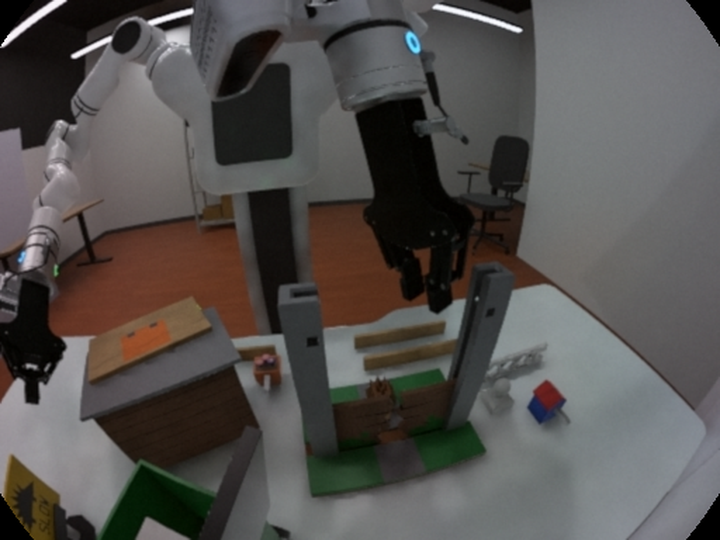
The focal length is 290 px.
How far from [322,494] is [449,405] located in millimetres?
158

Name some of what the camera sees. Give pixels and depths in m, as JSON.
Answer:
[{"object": "broken panel", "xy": [429, 402], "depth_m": 0.263}, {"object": "board", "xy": [155, 329], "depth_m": 0.259}, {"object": "shed", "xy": [183, 383], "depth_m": 0.210}, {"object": "fence", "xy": [468, 362], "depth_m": 0.232}, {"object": "slat", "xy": [384, 357], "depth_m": 0.385}]

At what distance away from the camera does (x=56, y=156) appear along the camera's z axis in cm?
28.2

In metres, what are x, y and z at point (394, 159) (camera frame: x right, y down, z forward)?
(0.021, -0.066, 0.166)

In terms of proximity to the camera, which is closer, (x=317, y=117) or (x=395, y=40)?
(x=395, y=40)

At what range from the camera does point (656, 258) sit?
3.592 feet

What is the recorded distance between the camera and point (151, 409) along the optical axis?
0.20 m

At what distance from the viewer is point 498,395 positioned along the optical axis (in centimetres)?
31.2

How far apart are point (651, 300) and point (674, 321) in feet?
0.70

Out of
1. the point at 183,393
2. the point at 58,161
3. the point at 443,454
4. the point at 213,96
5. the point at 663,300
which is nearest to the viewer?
the point at 213,96

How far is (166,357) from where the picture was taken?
233mm

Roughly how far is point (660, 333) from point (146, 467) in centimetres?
218.5

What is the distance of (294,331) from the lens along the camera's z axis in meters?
0.18

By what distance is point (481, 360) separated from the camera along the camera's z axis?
236 mm

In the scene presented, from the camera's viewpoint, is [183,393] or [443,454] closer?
[183,393]

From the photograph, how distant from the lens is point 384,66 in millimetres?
130

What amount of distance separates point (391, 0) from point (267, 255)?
0.59m

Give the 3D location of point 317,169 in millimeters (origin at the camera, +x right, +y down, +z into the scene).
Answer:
(-68, -159, 440)
